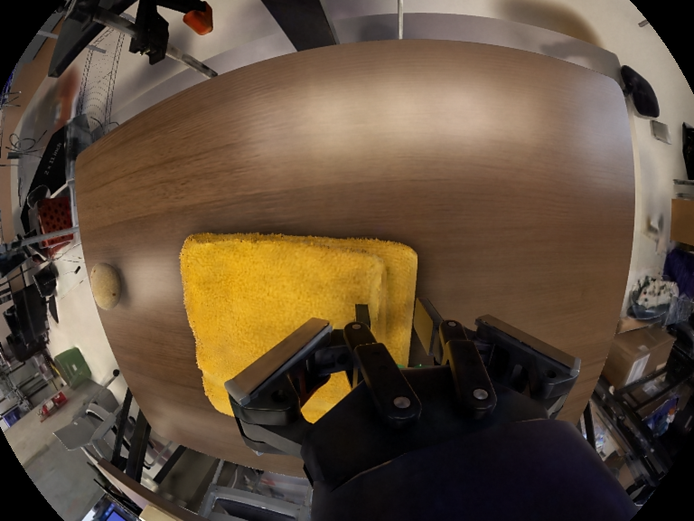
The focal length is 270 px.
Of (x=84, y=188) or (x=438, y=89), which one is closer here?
(x=438, y=89)

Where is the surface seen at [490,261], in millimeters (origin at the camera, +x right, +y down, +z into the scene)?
(102, 1, 170)

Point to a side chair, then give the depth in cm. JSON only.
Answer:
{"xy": [101, 421], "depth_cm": 88.2}

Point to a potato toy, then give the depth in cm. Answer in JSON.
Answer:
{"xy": [107, 299], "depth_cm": 19.7}

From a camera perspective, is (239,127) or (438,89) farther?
(239,127)

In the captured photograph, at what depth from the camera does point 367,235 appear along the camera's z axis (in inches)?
7.00

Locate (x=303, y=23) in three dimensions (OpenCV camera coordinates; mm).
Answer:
(-69, -373, 297)

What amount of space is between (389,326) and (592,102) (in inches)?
10.06

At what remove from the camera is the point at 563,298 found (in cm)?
16.7

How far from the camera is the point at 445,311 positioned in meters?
0.18

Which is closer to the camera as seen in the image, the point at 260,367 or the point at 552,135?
the point at 260,367

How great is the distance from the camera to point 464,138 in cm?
15.3

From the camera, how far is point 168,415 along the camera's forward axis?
273 millimetres

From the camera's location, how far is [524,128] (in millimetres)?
143

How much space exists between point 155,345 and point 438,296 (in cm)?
29.9

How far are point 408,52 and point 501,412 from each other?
0.685ft

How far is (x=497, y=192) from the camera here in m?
0.16

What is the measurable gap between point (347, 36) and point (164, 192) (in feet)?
3.05

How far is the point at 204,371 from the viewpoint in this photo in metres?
0.21
